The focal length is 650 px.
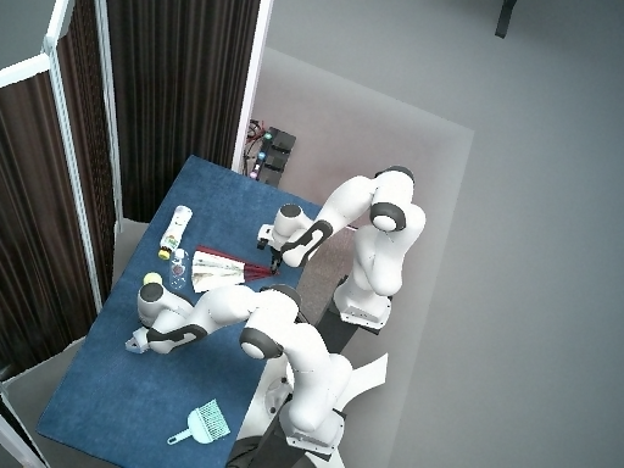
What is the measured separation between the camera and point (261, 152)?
3.585 m

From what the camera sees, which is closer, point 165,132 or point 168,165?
point 165,132

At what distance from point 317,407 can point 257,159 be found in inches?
77.70

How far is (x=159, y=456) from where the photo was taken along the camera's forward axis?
2065 mm

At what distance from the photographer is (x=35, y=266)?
2.092 metres

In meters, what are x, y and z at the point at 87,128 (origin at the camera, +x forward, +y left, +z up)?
(1.935, 0.670, 0.314)

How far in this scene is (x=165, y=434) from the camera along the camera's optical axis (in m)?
2.102

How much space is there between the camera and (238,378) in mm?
2239

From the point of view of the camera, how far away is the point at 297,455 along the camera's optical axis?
7.565 feet

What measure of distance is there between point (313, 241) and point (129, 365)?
76.0 centimetres

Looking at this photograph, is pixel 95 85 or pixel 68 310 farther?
pixel 68 310

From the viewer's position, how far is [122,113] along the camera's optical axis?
8.048 ft

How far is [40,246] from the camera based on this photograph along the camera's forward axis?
203.3 centimetres

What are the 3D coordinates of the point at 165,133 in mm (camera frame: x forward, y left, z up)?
(2535, 573, 392)

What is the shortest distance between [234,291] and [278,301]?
0.390ft

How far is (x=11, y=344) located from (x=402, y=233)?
152.1 centimetres

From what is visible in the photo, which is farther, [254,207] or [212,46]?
[254,207]
